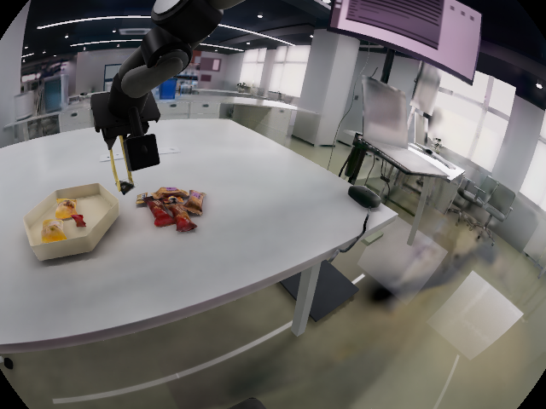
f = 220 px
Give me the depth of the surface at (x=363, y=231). 0.467 m
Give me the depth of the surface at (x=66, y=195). 0.343 m
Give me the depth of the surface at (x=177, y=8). 0.133 m
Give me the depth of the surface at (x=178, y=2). 0.129 m
